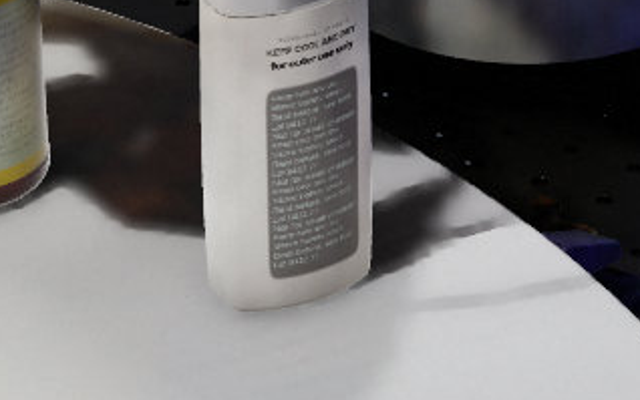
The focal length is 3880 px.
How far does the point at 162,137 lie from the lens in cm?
117.6

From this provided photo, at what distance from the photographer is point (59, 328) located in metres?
1.089

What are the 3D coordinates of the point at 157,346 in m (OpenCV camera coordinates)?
(-0.045, 0.041, 1.080)

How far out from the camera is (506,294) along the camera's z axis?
1.100 meters

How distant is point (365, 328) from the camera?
1.087 metres

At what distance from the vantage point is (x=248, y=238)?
108.0 cm

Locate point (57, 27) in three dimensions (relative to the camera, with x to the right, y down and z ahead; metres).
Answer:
(-0.083, -0.055, 1.235)

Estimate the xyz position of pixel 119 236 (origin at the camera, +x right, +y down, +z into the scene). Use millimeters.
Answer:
(-58, 11, 1129)

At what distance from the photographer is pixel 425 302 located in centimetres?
109.7

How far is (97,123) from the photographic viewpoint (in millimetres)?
1184

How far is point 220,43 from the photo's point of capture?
1.049 m

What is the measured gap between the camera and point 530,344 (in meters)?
1.079
